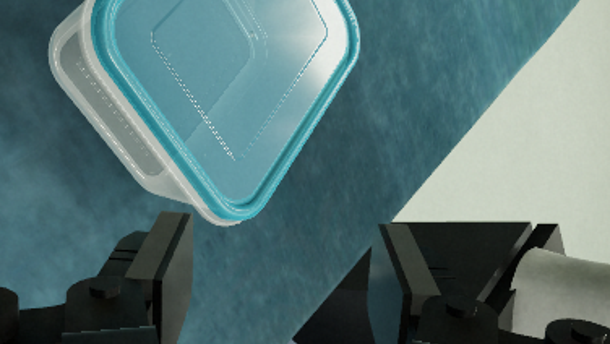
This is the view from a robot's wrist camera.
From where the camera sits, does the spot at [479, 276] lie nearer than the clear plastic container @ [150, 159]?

nope

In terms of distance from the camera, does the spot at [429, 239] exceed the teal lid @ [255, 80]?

yep

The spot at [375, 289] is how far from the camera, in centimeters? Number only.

15.3

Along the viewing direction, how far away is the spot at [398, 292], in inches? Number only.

5.0

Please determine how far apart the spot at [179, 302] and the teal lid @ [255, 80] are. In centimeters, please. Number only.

17.8

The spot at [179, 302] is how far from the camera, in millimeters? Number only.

144

